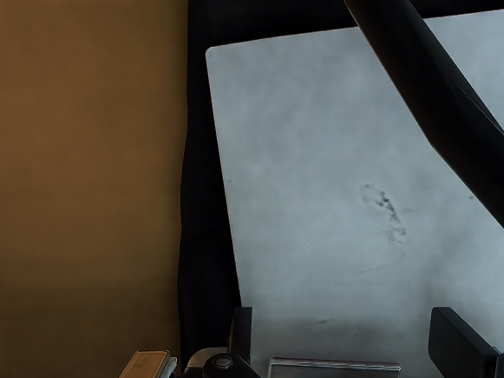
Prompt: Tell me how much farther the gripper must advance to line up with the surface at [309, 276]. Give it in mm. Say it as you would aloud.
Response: six millimetres

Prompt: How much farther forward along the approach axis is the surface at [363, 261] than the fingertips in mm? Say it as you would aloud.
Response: five millimetres

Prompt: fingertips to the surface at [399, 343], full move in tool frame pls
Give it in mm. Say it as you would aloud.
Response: twenty-nine millimetres right; sixteen millimetres down; seven millimetres forward

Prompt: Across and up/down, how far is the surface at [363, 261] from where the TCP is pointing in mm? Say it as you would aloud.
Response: ten millimetres right; twenty-three millimetres up

